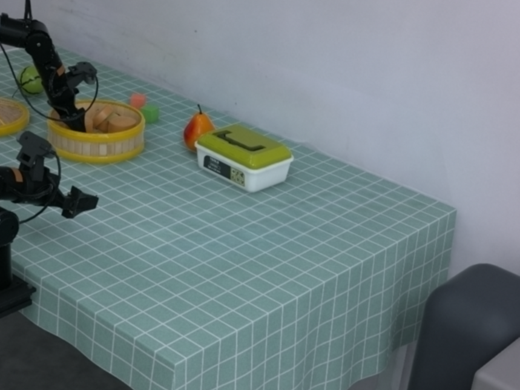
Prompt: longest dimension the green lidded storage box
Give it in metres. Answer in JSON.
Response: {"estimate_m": 0.21}

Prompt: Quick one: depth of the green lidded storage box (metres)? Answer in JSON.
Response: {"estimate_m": 2.00}

